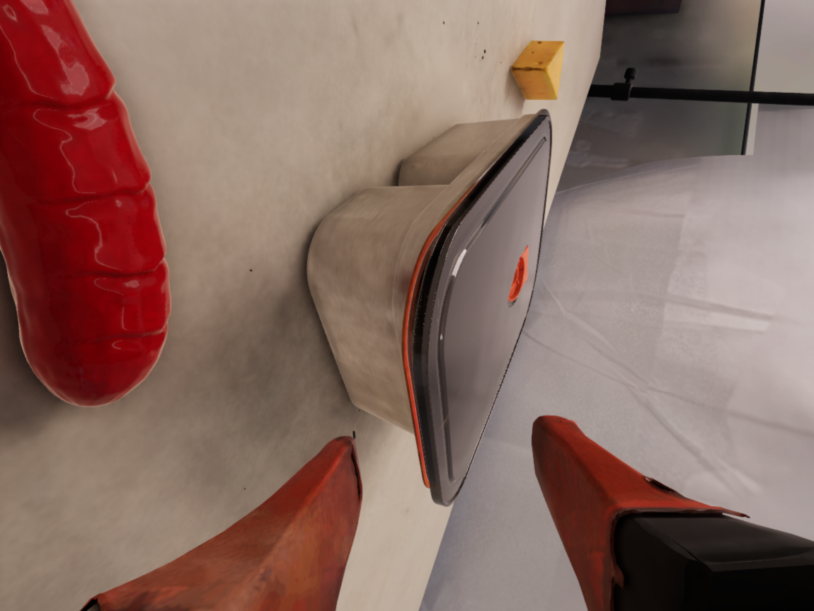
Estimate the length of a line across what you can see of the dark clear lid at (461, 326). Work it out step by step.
Actual size ≈ 15.2 cm
Edges: (423, 481), (505, 150)
Size in the image = √((505 − 423)² + (481 − 150)²) = 341 px
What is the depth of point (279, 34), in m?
0.139
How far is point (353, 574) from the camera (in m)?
0.297
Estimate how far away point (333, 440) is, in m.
0.113
